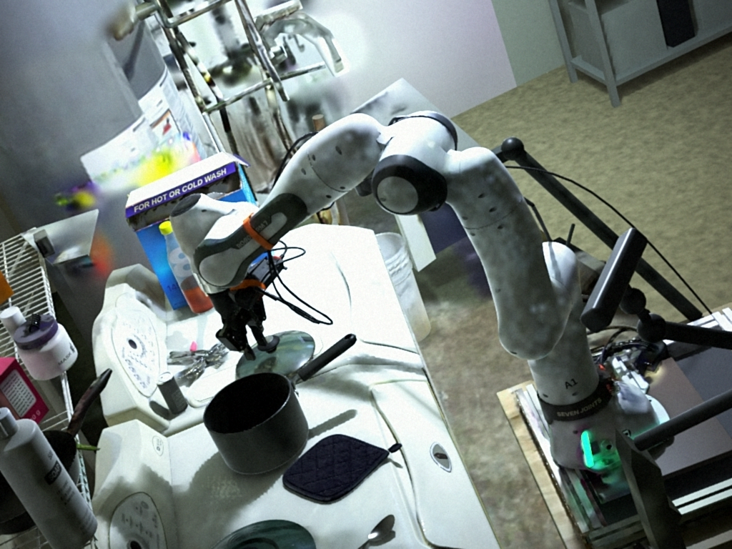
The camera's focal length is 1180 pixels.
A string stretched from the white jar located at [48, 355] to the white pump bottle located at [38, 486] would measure 0.53 metres.
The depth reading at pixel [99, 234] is 3.33 metres.
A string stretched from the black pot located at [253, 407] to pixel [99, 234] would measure 1.11 metres.
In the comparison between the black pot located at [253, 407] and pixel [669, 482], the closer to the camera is pixel [669, 482].
